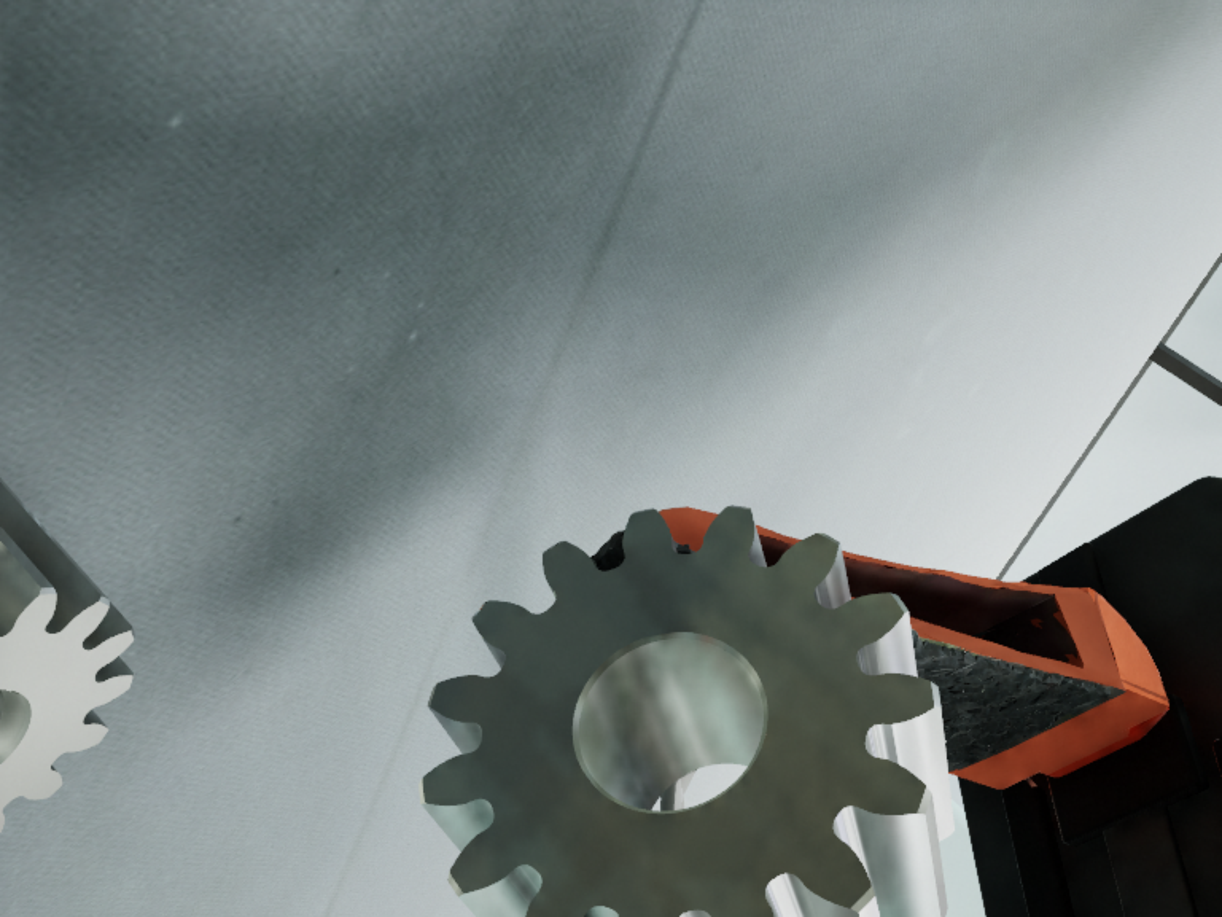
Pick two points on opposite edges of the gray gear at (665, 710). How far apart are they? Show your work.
Actual size ≈ 4.2 cm
Edges: (431, 710), (941, 710)
Size in pixels = 941 - 431 = 510 px
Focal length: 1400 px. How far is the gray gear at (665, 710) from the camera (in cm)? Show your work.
Depth = focal length * actual size / size in pixels = 1400 * 4.2 / 510 = 11.5 cm
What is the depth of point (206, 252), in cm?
18.0
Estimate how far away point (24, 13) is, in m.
0.14
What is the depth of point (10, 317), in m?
0.16
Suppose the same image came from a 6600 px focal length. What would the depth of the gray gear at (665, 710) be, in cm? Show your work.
Depth = focal length * actual size / size in pixels = 6600 * 4.2 / 510 = 54.4 cm
